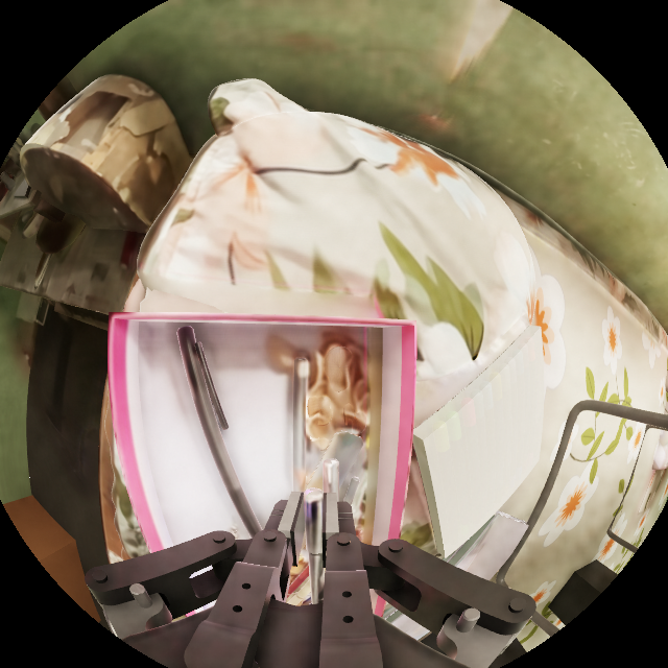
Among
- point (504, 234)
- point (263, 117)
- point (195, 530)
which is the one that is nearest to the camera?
point (195, 530)

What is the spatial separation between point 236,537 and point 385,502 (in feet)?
0.340

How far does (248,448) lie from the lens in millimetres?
134

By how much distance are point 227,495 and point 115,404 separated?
0.086m

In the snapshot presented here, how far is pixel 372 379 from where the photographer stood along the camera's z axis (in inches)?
6.14

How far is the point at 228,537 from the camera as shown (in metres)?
0.068

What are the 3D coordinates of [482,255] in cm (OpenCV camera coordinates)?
(12.3, -6.5, 18.2)

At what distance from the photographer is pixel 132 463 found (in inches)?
3.70

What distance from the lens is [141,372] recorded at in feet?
0.392

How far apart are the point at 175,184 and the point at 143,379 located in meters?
0.426

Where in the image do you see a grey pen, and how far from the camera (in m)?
(187, 339), 0.119 m

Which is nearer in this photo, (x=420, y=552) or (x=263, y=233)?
(x=420, y=552)

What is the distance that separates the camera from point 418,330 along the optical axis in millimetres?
162

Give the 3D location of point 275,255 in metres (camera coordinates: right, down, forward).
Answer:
(-0.035, -0.047, 0.146)

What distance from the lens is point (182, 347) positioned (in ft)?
0.387

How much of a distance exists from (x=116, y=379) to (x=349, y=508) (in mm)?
129

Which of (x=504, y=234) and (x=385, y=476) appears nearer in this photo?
(x=385, y=476)

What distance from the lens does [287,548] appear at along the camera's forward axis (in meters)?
0.071
